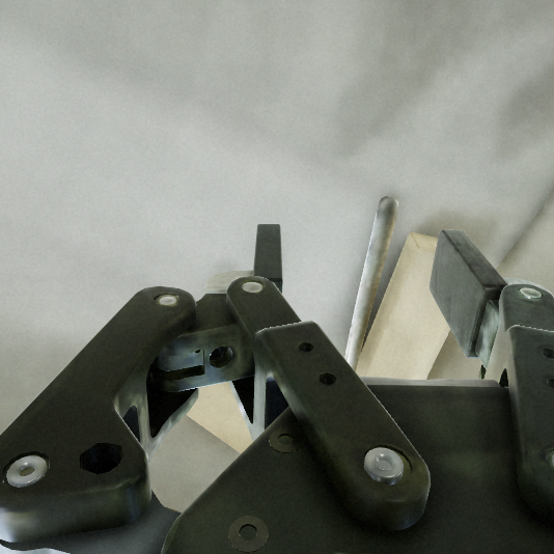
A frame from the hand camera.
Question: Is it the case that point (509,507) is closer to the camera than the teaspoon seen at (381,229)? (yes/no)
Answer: Yes.

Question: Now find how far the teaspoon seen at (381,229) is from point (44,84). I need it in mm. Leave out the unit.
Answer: 129

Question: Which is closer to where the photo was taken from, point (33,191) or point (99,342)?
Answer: point (99,342)

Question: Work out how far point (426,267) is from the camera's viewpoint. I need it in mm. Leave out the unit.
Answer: 200

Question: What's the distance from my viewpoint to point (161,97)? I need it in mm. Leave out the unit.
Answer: 182

